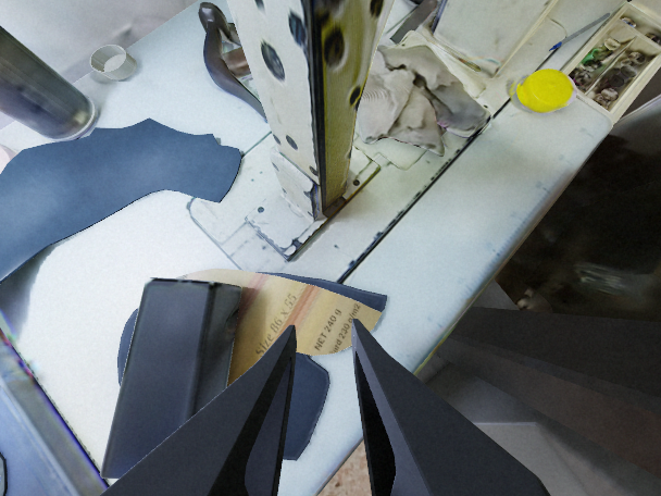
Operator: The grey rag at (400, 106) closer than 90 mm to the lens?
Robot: no
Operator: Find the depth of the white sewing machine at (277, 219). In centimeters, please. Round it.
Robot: Approximately 21 cm.
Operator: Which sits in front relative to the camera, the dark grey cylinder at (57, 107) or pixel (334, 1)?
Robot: The closer one is pixel (334, 1).
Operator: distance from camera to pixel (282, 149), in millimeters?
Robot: 156 mm.
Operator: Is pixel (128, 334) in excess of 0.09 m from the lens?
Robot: yes
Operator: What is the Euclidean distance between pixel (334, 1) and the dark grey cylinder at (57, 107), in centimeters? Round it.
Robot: They're about 33 cm apart.
